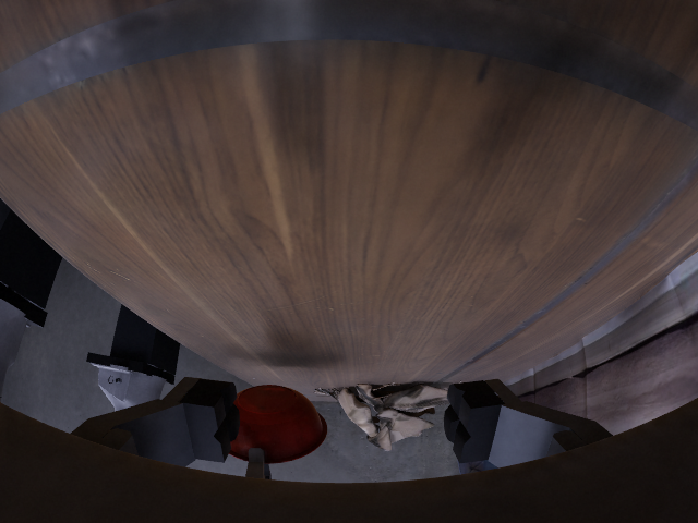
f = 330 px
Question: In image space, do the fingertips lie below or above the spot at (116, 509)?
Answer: above

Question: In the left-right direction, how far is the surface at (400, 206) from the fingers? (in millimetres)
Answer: right: 31 mm

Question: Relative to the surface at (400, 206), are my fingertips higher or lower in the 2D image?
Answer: lower

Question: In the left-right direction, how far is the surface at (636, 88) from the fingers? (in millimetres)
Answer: right: 122 mm

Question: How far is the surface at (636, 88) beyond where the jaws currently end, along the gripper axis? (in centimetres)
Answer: 0.7 cm

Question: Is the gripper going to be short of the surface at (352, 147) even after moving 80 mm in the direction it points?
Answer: no

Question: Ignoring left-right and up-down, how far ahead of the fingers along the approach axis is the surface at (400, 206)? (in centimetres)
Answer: 8.5 cm

